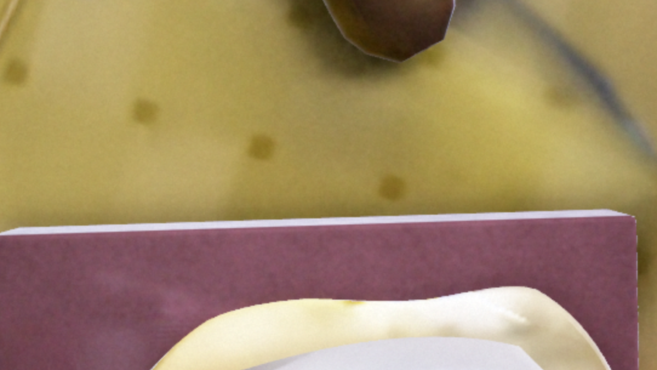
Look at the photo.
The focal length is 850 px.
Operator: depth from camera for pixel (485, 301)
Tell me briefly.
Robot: Around 12.7 cm.
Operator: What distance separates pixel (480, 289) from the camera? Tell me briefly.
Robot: About 13.1 cm.
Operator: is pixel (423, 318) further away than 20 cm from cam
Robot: No
